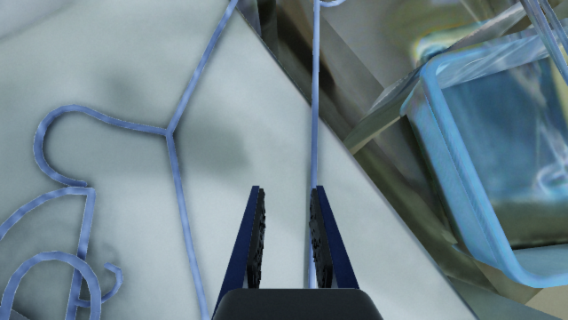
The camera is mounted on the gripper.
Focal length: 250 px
Q: What depth does the camera see the light blue basket at pixel [519, 49] at, in m? No need to be exact. Leave out the unit.
A: 0.26
Q: Checking: how far is the light blue basket at pixel [519, 49] from the blue hanger at pixel [195, 276], in m? No need to be exact. Leave out the unit.
A: 0.38
Q: The spot at pixel [382, 138] from the spot at pixel [518, 188], distance, in m? No need to be exact. Leave out the unit.
A: 0.15
Q: If I'm looking through this camera, how far away is the blue hanger at pixel [195, 276], in m? No need to be exact. Leave out the unit.
A: 0.18
